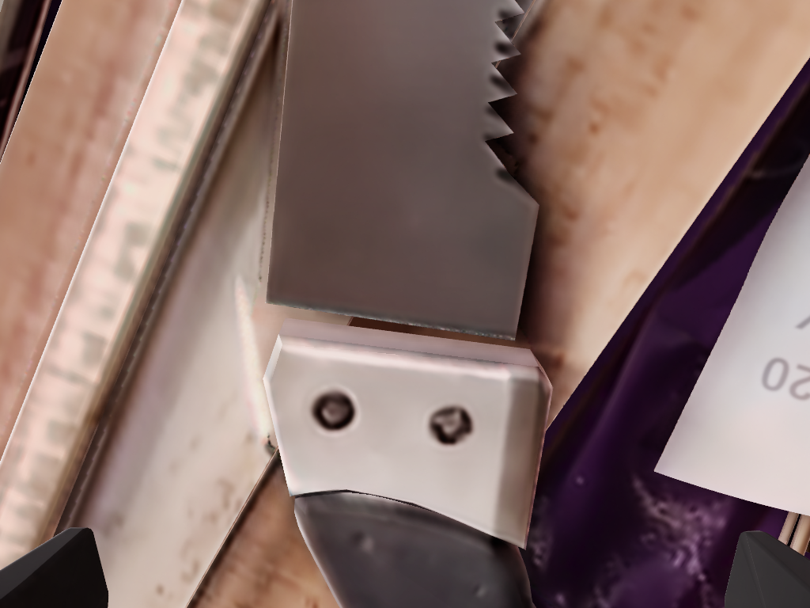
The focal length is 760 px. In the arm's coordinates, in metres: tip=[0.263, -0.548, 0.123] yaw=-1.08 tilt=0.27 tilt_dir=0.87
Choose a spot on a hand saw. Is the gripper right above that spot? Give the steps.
Hand saw: at (391, 140)
Spot straight below the gripper: (447, 393)
Gap right in the image ≈ -0.013 m
Gap up in the image ≈ 0.056 m
Image right, in the arm's axes = (cos(yaw), sin(yaw)) = (cos(-1.08), sin(-1.08)) = (0.471, -0.882)
Image up, in the arm's axes = (-sin(yaw), cos(yaw)) = (0.882, 0.471)
Move = gap right * image right + gap up * image up = -0.013 * (0.471, -0.882) + 0.056 * (0.882, 0.471) = (0.043, 0.038) m
Target = tip + move = (0.263, -0.548) + (0.043, 0.038) = (0.306, -0.510) m
Length of the move = sqrt(0.043^2 + 0.038^2) = 0.057 m
Lined up (within 0.02 m)? 0.057 >= 0.02, so no
